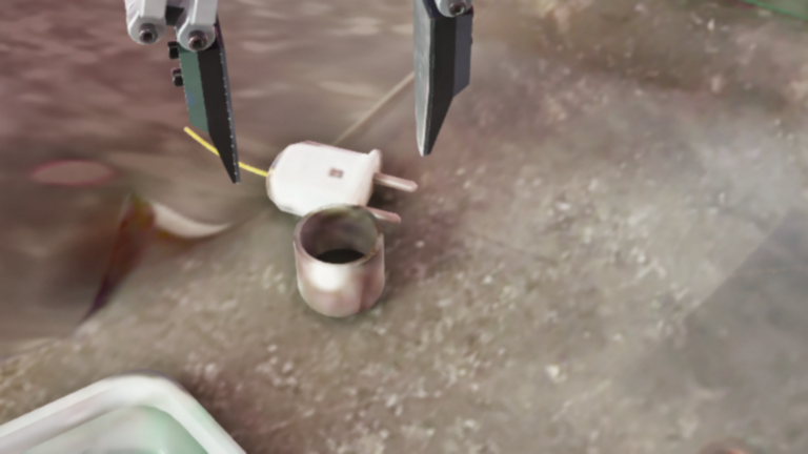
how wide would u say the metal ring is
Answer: 2.9cm.
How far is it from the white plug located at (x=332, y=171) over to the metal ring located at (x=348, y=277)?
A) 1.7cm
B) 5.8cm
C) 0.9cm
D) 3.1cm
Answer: B) 5.8cm
